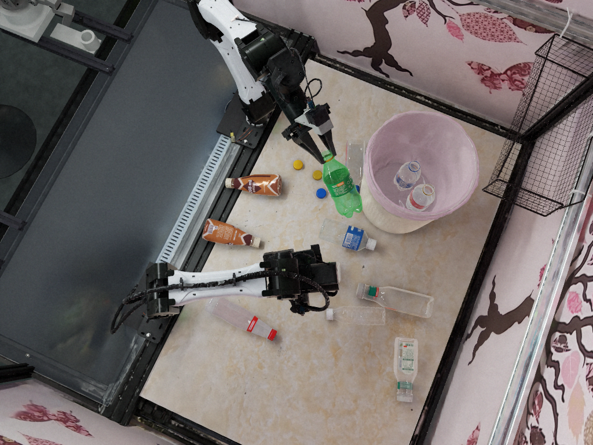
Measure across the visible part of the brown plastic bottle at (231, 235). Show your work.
Physical size ≈ 14.7 cm
Endpoints: (203, 228), (255, 241)
Size in pixels = √((255 − 203)² + (241 − 228)²) = 54 px
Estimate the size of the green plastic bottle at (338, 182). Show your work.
Physical size ≈ 14.8 cm
Endpoints: (324, 151), (353, 212)
Size in pixels = √((353 − 324)² + (212 − 151)²) = 68 px
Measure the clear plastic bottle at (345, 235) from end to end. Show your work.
Physical size ≈ 14.4 cm
Endpoints: (320, 227), (370, 244)
Size in pixels = √((370 − 320)² + (244 − 227)²) = 53 px
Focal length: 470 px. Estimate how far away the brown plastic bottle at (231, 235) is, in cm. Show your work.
Distance from the camera = focal length × physical size / size in pixels = 470 × 14.7 / 54 = 127.9 cm
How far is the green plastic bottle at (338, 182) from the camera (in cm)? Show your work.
Distance from the camera = focal length × physical size / size in pixels = 470 × 14.8 / 68 = 102.3 cm
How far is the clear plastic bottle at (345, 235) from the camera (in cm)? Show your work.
Distance from the camera = focal length × physical size / size in pixels = 470 × 14.4 / 53 = 127.7 cm
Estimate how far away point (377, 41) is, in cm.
138.2
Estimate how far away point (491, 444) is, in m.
0.860
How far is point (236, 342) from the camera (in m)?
1.293
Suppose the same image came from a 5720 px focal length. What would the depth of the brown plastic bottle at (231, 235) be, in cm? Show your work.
Distance from the camera = focal length × physical size / size in pixels = 5720 × 14.7 / 54 = 1557.1 cm
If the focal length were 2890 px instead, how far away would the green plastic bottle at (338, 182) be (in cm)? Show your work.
Distance from the camera = focal length × physical size / size in pixels = 2890 × 14.8 / 68 = 629.0 cm
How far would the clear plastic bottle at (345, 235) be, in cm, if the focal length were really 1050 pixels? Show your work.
Distance from the camera = focal length × physical size / size in pixels = 1050 × 14.4 / 53 = 285.3 cm
